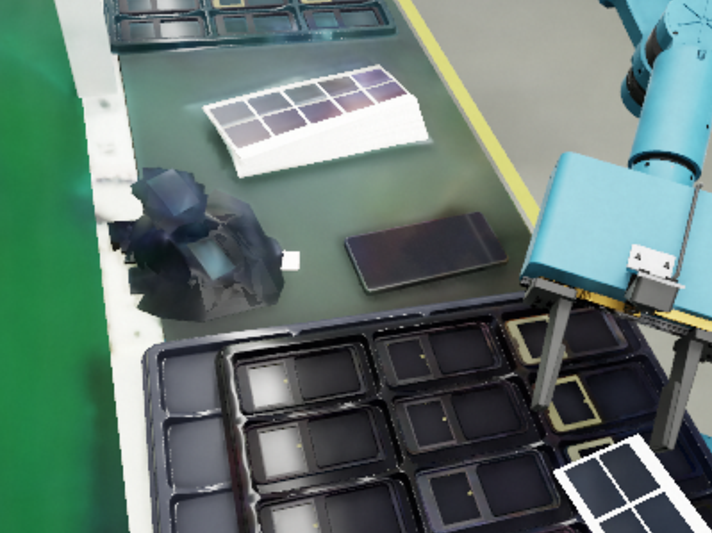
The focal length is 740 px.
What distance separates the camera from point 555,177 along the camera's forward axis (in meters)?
0.491

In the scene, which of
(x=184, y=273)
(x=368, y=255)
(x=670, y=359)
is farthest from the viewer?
(x=670, y=359)

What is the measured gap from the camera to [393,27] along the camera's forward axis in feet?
3.251

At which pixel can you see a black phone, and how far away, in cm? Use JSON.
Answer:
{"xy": [430, 254], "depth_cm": 74.1}

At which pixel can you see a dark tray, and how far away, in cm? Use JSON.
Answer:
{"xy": [250, 496], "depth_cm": 53.5}

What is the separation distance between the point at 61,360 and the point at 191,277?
0.133 meters

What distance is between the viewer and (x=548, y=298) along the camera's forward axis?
0.479 meters

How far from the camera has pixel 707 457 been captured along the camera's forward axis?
0.587 meters

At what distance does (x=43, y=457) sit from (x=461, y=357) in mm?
350

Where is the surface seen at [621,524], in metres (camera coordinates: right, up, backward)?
(0.195, -0.190, -0.542)

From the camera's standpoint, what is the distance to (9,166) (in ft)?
2.570

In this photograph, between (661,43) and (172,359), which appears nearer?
(661,43)

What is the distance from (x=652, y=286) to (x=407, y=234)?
0.350 m

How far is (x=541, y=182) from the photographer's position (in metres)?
2.149

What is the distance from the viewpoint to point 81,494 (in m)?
0.566

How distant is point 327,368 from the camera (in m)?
0.622

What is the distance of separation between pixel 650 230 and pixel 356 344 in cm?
26.7

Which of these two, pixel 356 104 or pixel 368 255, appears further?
pixel 356 104

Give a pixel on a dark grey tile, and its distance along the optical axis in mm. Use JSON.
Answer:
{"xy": [589, 487], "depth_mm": 559}

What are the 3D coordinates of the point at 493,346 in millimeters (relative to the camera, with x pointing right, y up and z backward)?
(120, -70, -644)
